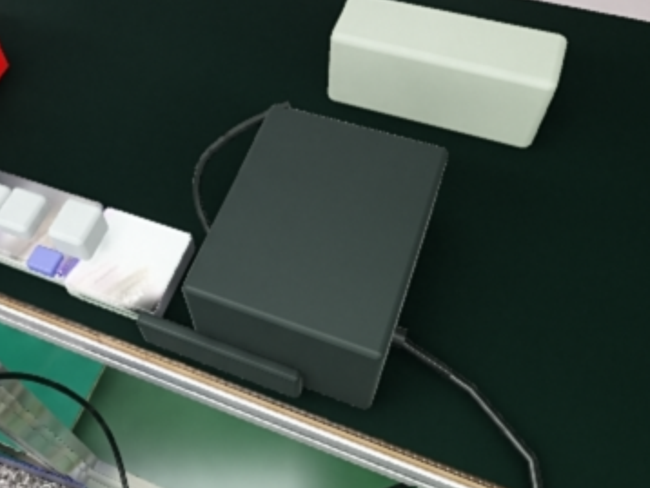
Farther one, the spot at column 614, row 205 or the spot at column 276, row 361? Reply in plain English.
Of the pair the spot at column 614, row 205 and the spot at column 276, row 361, the one farther out is the spot at column 614, row 205.
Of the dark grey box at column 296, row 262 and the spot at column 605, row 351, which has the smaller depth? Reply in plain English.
Comparing how far the dark grey box at column 296, row 262 and the spot at column 605, row 351 are from the camera, the nearer is the dark grey box at column 296, row 262.
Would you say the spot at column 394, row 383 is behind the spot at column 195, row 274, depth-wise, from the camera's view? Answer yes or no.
yes
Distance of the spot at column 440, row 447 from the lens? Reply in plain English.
The spot at column 440, row 447 sits 40.8cm from the camera.
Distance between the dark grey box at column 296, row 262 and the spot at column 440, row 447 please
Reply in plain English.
A string stretched from the dark grey box at column 296, row 262 to the spot at column 440, row 447 would measure 13.6cm.
